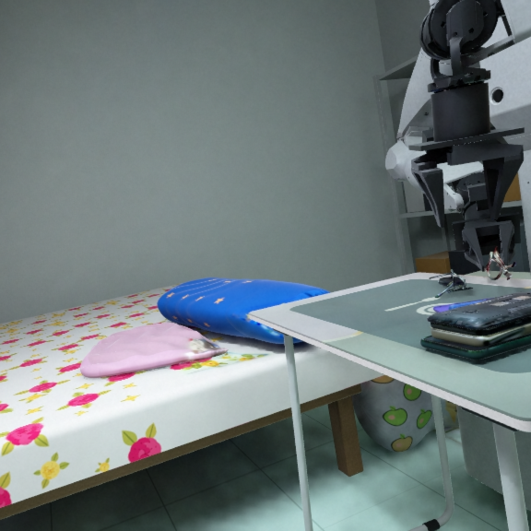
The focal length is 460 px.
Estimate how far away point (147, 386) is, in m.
1.039
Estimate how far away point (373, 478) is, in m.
1.215
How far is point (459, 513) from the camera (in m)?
1.034
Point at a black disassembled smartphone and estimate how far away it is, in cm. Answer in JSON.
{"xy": [483, 312], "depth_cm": 48.6}
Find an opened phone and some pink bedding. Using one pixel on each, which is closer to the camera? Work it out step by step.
Opened phone: at (450, 328), depth ~ 49.1 cm
Pink bedding: at (107, 362), depth ~ 118.1 cm
Depths: 49.1 < 118.1
Closer to the camera: opened phone
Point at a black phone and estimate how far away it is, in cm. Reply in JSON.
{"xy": [514, 343], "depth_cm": 46.4}
